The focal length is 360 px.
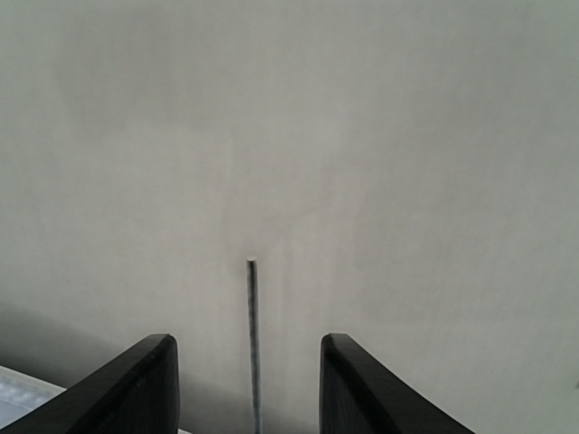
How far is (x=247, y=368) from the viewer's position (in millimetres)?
130

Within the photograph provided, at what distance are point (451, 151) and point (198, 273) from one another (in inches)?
3.24

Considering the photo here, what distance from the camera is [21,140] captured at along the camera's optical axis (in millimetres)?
88

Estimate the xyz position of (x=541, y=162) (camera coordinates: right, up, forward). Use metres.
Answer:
(0.072, 0.016, 0.108)

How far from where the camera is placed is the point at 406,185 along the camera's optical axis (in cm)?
10.6

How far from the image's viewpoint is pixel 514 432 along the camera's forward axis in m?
0.163

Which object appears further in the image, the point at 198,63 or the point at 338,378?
the point at 198,63

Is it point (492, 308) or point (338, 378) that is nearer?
point (338, 378)

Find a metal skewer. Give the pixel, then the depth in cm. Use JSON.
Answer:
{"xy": [253, 340], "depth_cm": 9.0}

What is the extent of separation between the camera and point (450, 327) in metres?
0.132

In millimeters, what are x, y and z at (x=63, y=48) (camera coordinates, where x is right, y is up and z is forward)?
(-53, 39, 81)

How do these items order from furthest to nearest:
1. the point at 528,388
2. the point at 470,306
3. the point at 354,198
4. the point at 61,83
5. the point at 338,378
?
the point at 528,388 > the point at 470,306 > the point at 354,198 > the point at 61,83 > the point at 338,378

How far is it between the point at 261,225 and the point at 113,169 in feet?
0.144

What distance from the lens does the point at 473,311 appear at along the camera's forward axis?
0.426 ft

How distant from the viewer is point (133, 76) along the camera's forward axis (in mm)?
85

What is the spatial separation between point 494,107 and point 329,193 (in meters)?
0.049

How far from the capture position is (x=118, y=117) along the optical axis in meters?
0.088

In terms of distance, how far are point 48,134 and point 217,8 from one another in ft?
0.174
